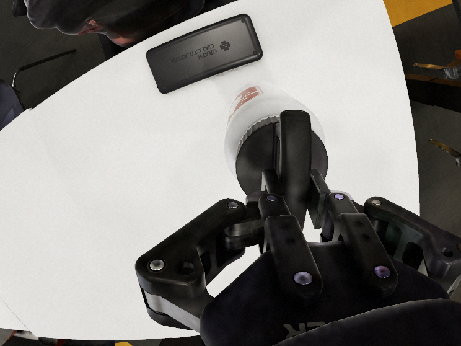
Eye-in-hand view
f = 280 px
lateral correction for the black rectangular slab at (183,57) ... left
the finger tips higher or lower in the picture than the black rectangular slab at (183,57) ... lower
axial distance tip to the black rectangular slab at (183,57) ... 12 inches
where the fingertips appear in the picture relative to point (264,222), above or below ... above
